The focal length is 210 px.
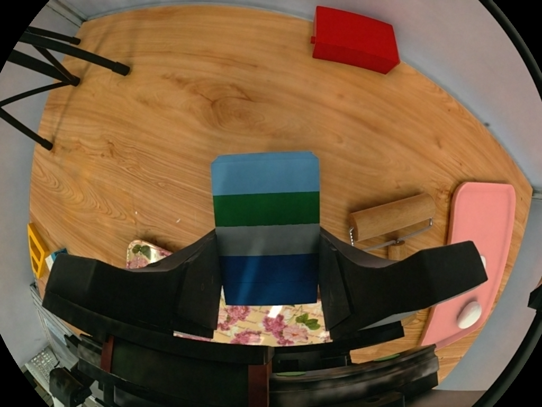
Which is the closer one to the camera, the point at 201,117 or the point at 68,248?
the point at 201,117

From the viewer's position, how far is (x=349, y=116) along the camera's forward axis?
208 mm

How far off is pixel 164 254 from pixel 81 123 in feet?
0.848

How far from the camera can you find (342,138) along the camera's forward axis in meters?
0.211

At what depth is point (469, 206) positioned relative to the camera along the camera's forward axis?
0.209 meters

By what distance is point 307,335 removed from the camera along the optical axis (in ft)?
0.776

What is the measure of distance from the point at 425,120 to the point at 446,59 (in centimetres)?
10.4

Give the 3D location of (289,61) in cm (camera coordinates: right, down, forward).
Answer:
(2.2, -16.5, 20.2)

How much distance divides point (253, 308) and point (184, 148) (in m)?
0.208

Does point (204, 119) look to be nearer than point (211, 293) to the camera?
No

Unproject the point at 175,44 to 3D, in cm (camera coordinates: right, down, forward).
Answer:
(-12.8, -21.4, 20.0)

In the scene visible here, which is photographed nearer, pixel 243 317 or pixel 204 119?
pixel 204 119

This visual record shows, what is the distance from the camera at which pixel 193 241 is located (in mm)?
229

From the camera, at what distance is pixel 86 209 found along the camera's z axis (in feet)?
0.756

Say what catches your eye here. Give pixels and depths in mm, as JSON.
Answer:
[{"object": "wooden rolling pin", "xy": [370, 217], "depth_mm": 192}, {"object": "white dough ball", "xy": [476, 308], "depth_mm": 203}, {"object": "black music stand", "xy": [115, 66], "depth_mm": 178}, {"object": "red block", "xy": [372, 52], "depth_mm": 165}]

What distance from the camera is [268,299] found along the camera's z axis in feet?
0.425

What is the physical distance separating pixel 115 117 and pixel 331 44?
0.288 m

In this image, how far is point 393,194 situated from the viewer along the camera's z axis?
21.6cm
